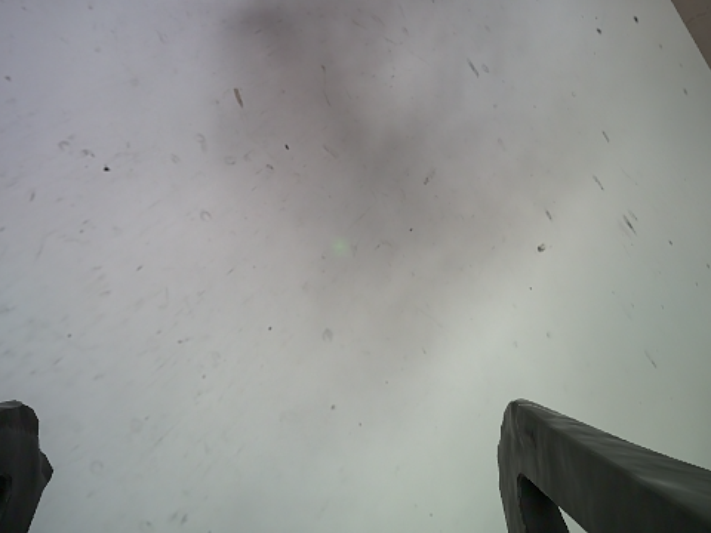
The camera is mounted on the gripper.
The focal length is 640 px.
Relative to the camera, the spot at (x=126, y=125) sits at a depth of 236 mm.
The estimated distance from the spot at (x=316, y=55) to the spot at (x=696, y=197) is 340 mm.
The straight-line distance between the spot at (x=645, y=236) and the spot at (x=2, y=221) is 385 mm.
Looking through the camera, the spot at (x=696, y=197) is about 491 mm away.
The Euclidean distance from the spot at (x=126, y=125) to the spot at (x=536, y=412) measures 194 mm.
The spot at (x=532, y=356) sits 339 mm from the camera.
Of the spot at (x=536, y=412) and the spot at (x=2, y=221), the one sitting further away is the spot at (x=2, y=221).
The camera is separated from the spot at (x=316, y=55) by 299 mm.
